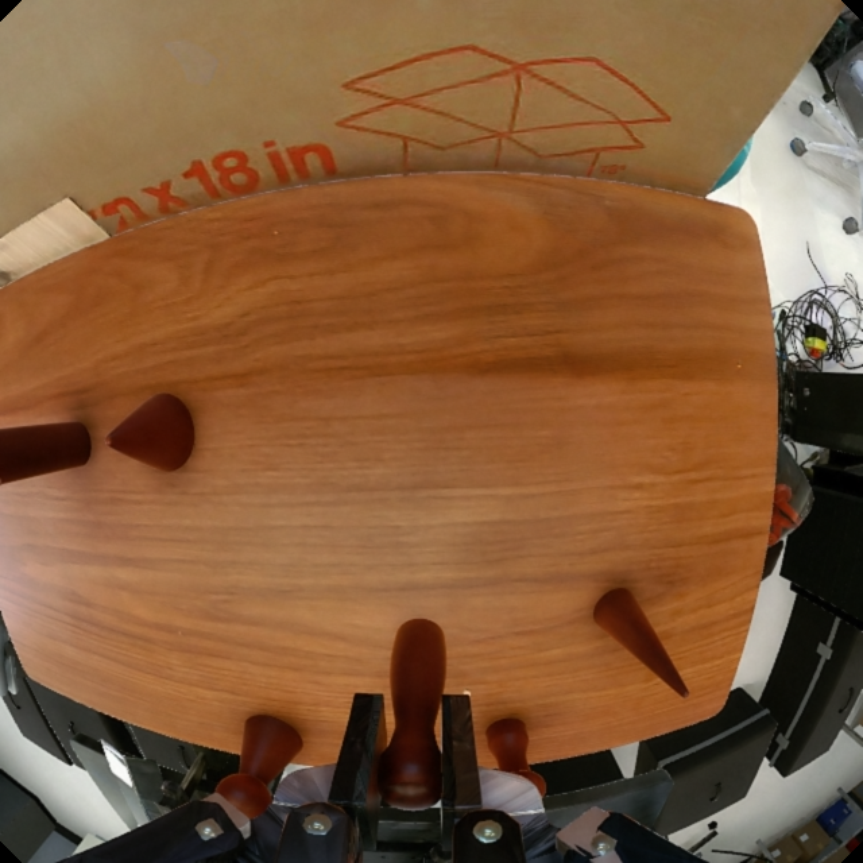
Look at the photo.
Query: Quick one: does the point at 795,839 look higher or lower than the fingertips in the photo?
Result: lower
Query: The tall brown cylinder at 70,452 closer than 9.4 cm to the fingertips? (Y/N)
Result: N
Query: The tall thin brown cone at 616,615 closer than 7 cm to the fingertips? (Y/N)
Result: N
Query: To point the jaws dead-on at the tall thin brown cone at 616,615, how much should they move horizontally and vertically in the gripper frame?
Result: 9.2 cm to the right, then 1.8 cm down
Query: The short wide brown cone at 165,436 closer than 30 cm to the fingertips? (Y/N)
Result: Y
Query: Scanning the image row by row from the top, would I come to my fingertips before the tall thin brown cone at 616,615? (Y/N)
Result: N
